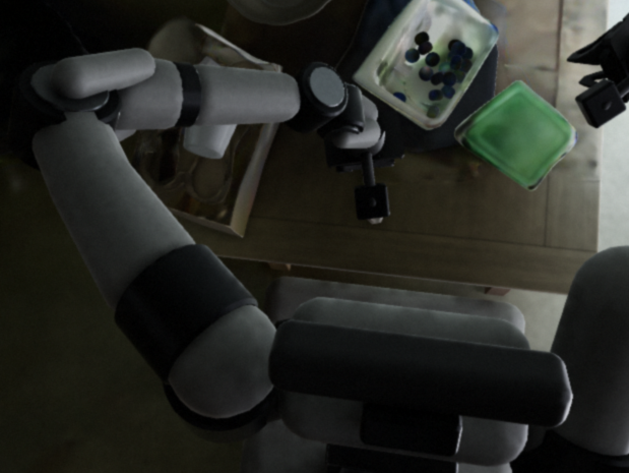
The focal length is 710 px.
Which sits in front relative to the camera, the spot at pixel x=624, y=462 or the green lid located at x=505, y=132?
A. the green lid located at x=505, y=132
B. the spot at pixel x=624, y=462

B

What's the range from the camera to the spot at pixel x=453, y=50?
A. 70.8 centimeters
B. 173.2 centimeters
C. 110.7 centimeters
D. 45.3 centimeters

C

Please estimate how far the green lid located at x=505, y=132 lies from the spot at pixel x=453, y=50.
A. 17.1 centimeters
B. 11.1 centimeters

A

Distance of the spot at pixel x=624, y=462 relative to the spot at pixel x=166, y=166?
A. 140.5 centimeters
B. 266.6 centimeters
C. 74.1 centimeters

C

I'm trying to figure out if the spot at pixel x=360, y=56 or the spot at pixel x=299, y=310 is closer to the camera. Which?
A. the spot at pixel x=299, y=310
B. the spot at pixel x=360, y=56

A

I want the depth gap: how far behind the spot at pixel x=166, y=166 is the spot at pixel x=376, y=293?
A. 91.9 centimeters
B. 46.4 centimeters
C. 23.4 centimeters

C

